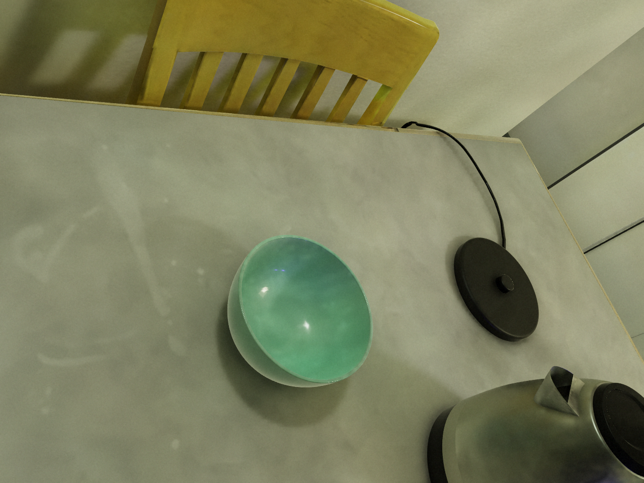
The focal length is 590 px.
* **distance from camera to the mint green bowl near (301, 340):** 60 centimeters
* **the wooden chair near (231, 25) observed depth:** 67 centimeters
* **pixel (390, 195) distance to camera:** 83 centimeters
